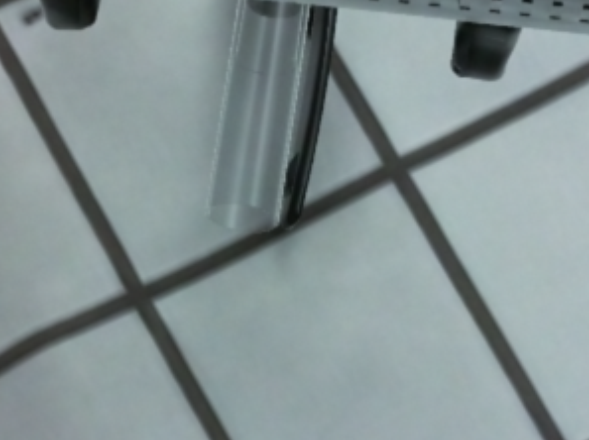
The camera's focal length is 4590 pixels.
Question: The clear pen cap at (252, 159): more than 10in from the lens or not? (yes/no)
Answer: yes

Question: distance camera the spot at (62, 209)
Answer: about 24.1in

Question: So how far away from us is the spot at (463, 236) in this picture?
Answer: about 24.1in

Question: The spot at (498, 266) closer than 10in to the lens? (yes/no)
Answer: no

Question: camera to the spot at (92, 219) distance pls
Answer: about 24.1in

